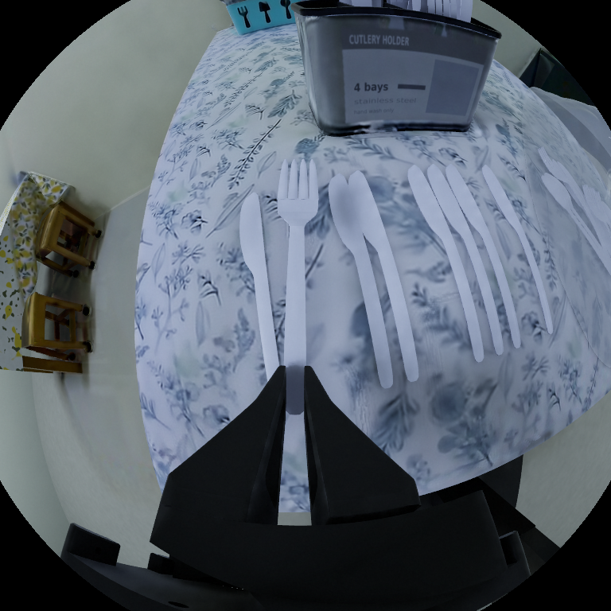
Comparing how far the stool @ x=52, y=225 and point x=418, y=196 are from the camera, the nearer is point x=418, y=196.
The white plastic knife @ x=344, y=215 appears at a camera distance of 175 mm.
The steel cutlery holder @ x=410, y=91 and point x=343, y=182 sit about 115 mm from each other.
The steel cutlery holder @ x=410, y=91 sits 140 mm from the camera.
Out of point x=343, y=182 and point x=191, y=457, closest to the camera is point x=191, y=457.
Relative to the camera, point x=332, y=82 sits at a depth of 136 mm.
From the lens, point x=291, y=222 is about 130 mm away.
